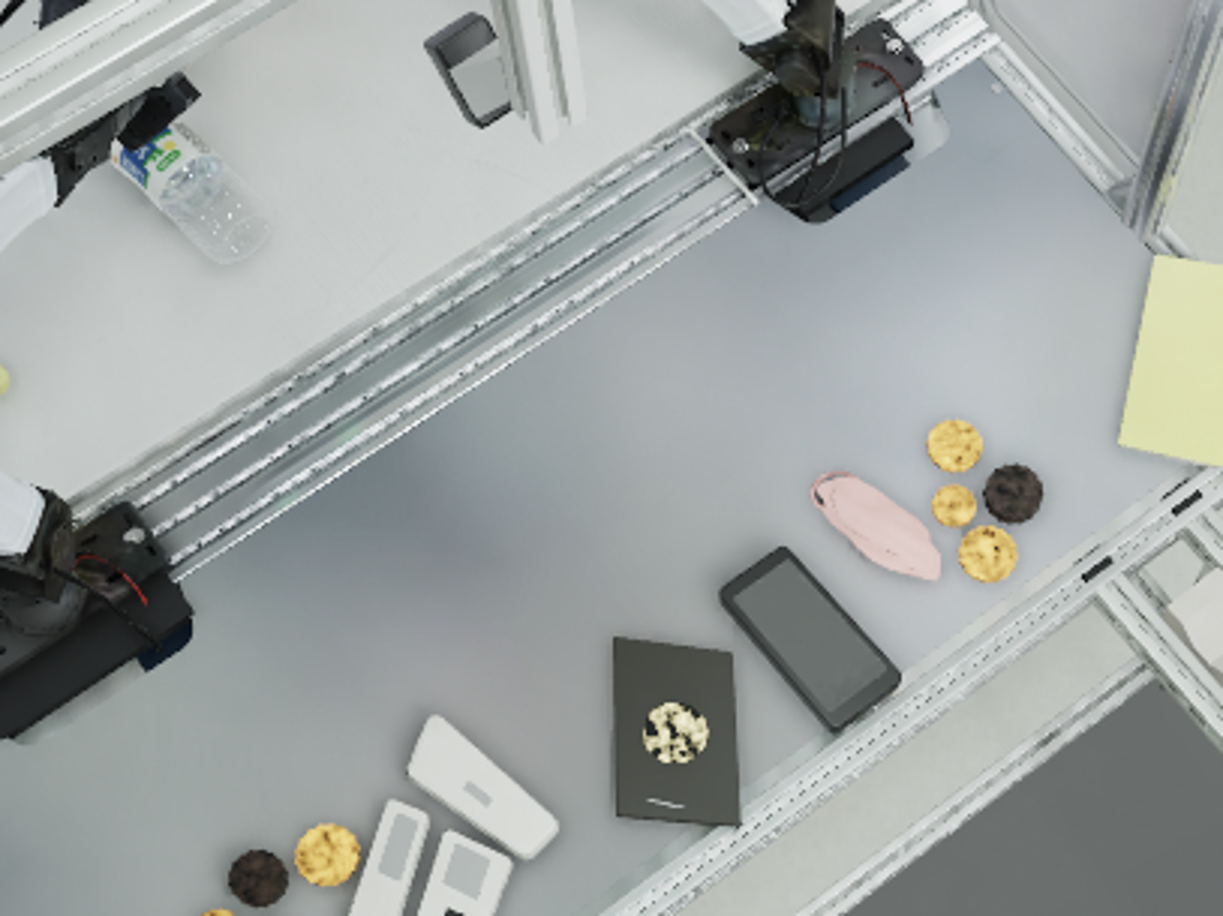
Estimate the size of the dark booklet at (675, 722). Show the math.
Physical size: about 15.0 cm
Edges: (673, 645), (679, 822)
Size in the image = sqrt((679 - 673)^2 + (822 - 645)^2) = 177 px
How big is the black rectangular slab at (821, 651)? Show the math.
Physical size: about 15.6 cm
Edges: (751, 567), (869, 708)
Size in the image = sqrt((869 - 751)^2 + (708 - 567)^2) = 184 px
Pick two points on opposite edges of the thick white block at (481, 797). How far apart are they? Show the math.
Physical size: about 13.5 cm
Edges: (417, 740), (540, 849)
Size in the image = sqrt((540 - 417)^2 + (849 - 740)^2) = 164 px
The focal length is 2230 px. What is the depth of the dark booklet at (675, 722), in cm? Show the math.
Distance from the camera = focal length * physical size / size in the image = 2230 * 15.0 / 177 = 189.0 cm
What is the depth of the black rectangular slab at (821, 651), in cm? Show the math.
Distance from the camera = focal length * physical size / size in the image = 2230 * 15.6 / 184 = 189.1 cm
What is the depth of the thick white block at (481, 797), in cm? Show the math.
Distance from the camera = focal length * physical size / size in the image = 2230 * 13.5 / 164 = 183.6 cm
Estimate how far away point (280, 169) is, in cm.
199.0
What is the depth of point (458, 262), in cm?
198.5
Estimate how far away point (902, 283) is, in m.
1.983
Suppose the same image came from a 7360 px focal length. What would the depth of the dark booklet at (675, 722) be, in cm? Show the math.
Distance from the camera = focal length * physical size / size in the image = 7360 * 15.0 / 177 = 623.7 cm
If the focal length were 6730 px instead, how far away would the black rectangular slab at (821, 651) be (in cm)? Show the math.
Distance from the camera = focal length * physical size / size in the image = 6730 * 15.6 / 184 = 570.6 cm
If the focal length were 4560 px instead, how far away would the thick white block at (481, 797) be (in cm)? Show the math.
Distance from the camera = focal length * physical size / size in the image = 4560 * 13.5 / 164 = 375.4 cm
